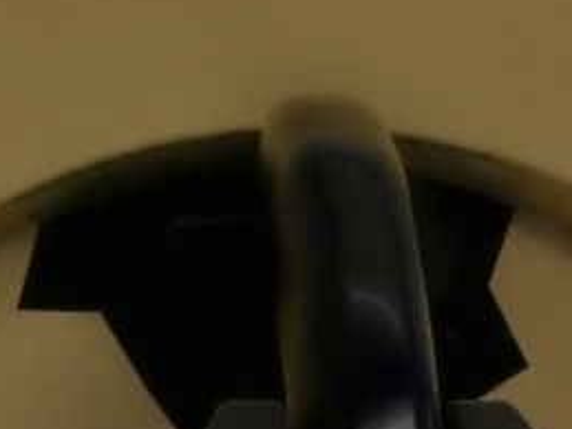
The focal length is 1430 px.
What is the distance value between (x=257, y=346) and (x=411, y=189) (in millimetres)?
23

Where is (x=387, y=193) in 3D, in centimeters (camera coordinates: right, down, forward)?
(0.7, -0.1, 10.0)

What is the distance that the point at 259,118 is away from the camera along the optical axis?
146 millimetres

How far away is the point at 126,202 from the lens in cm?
15.0

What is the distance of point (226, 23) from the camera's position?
0.492 ft

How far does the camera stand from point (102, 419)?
0.142 m

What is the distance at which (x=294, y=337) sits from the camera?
0.308 ft

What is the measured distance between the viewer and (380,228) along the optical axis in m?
0.096

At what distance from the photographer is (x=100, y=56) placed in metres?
0.147

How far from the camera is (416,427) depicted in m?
0.084

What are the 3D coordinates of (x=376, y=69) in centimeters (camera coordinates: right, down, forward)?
(0.9, -1.5, 14.9)

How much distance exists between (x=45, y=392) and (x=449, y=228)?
1.76 inches

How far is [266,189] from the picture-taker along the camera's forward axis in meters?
0.115

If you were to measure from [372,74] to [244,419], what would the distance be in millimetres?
69

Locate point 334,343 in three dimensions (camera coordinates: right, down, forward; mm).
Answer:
(3, 8, 88)
